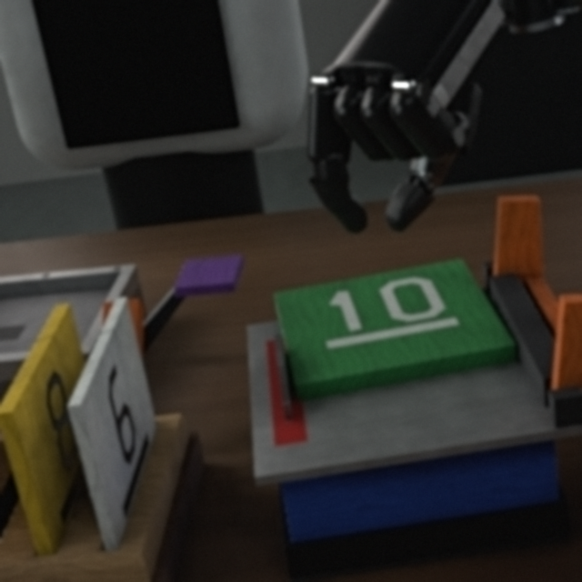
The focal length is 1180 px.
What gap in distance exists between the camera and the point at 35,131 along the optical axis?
1.071m

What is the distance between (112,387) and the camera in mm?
591

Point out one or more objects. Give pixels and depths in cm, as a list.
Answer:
- white gauge [103,405]: 57.3 cm
- green gauge [366,338]: 62.3 cm

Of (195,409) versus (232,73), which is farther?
(232,73)

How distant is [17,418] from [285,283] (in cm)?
38.9

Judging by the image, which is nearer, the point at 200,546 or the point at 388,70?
the point at 388,70

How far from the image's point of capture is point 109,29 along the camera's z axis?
3.323 feet

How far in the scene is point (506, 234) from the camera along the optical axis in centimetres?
64.6

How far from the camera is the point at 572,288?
83.0 centimetres

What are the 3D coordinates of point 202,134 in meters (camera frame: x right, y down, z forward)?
(-0.079, -0.140, 1.059)

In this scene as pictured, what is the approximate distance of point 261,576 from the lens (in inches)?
23.45

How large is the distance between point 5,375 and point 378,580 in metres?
0.306

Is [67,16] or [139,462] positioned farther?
[67,16]

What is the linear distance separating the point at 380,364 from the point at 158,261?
1.396ft

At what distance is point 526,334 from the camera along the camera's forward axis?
0.589 meters

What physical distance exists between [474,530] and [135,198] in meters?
0.612

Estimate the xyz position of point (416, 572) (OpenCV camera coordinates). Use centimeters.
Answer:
(6.1, 13.8, 58.1)

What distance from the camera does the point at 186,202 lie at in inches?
43.21
